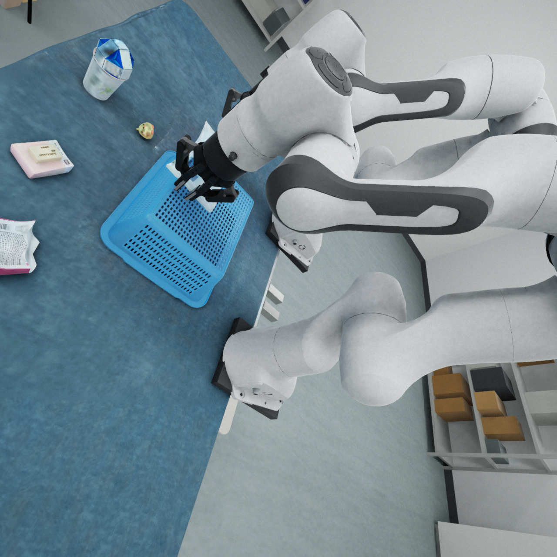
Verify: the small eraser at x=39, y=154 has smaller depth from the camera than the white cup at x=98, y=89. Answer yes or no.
Yes.
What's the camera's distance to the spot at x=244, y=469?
1569 mm.
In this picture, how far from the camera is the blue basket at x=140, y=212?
600 mm.
